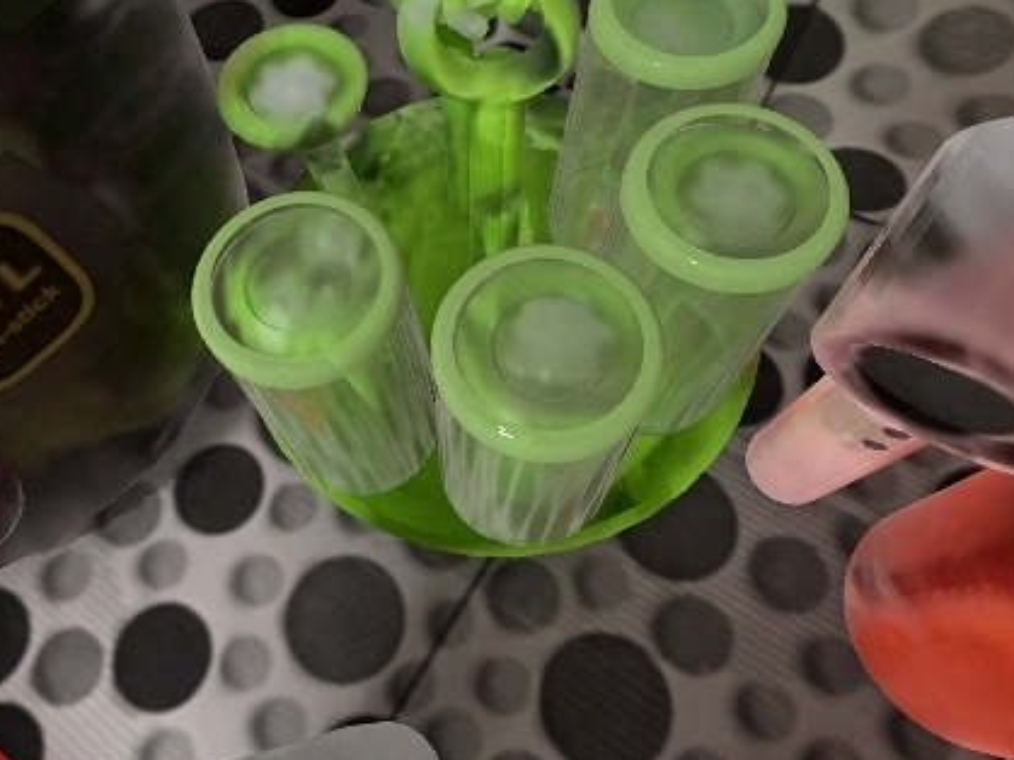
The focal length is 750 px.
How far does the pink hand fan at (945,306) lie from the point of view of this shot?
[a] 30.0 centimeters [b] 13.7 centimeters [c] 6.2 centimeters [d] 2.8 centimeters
[b] 13.7 centimeters
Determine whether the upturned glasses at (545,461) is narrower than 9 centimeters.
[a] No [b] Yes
[b] Yes
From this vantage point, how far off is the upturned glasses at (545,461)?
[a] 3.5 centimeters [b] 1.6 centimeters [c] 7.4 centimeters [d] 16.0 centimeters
[d] 16.0 centimeters
